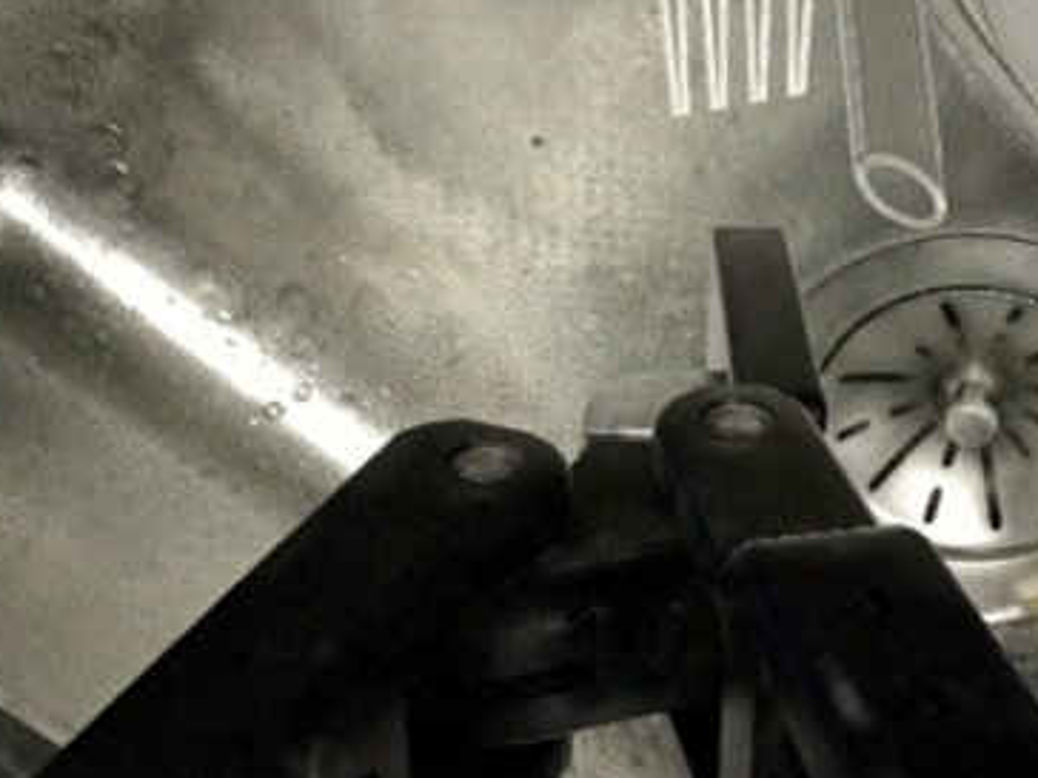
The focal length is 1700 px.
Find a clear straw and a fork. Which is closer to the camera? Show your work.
Clear straw: pixel (888, 149), depth ≈ 19.7 cm
Fork: pixel (674, 24), depth ≈ 23.8 cm
Compare the depths: 19.7 < 23.8
Answer: clear straw
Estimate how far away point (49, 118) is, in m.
0.44
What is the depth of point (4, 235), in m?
0.45
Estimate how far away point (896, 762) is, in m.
0.08
